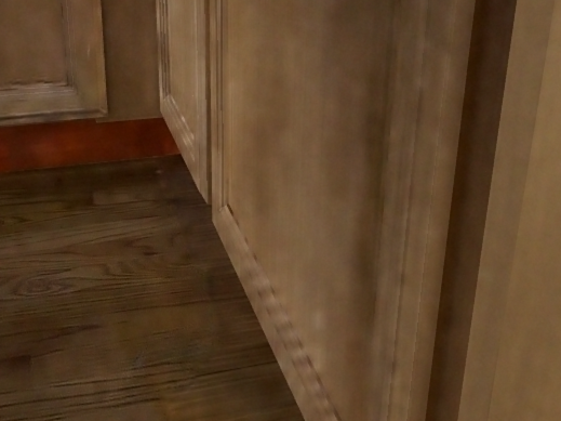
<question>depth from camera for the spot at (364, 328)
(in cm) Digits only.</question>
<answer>53.9</answer>
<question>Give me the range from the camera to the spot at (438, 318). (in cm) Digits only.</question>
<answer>47.1</answer>
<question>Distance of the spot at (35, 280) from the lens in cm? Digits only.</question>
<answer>106.9</answer>
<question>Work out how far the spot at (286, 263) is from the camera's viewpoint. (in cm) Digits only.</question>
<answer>70.3</answer>
